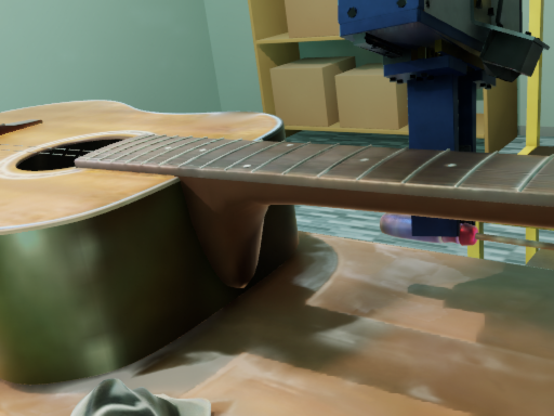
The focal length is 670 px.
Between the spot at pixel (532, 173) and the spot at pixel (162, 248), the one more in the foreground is the spot at pixel (532, 173).
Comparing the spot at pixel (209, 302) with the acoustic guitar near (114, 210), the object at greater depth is the spot at pixel (209, 302).
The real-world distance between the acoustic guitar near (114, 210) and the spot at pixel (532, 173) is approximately 0.193 m.
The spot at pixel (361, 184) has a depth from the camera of 0.294 m.
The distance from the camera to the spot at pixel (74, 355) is 0.341 m.
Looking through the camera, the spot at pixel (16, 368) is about 0.346 m away.
